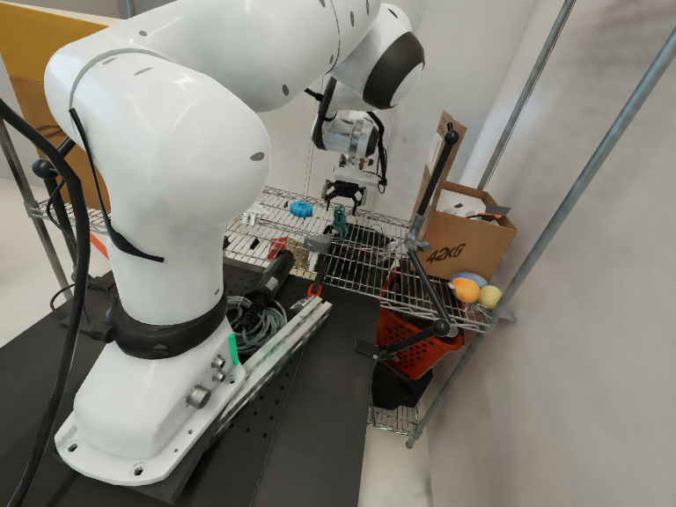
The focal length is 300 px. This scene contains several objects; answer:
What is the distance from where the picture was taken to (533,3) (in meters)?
1.253

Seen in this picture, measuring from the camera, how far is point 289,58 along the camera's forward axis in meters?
0.273

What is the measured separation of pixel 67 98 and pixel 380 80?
33.8 cm

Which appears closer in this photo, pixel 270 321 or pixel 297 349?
pixel 297 349

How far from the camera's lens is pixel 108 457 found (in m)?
0.327

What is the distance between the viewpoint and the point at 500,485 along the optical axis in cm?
73.4

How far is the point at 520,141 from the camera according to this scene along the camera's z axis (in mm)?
1071

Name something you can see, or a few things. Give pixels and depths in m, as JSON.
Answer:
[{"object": "teal coiled cord", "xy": [343, 214], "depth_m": 1.079}, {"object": "grey triangular bracket", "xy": [322, 246], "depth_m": 0.920}]

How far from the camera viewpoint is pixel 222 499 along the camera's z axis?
1.202 feet

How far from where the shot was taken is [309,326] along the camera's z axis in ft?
1.848

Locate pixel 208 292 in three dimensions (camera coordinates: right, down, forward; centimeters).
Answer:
(-14.6, 4.4, 33.8)

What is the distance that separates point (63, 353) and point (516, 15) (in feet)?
5.962

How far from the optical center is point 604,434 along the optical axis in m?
0.513

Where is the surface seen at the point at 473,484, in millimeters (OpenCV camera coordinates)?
(381, 651, 844)

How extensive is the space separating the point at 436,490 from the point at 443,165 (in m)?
1.109

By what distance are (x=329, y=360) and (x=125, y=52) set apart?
518 millimetres

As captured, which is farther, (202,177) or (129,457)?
(129,457)

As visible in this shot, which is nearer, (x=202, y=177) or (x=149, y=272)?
(x=202, y=177)
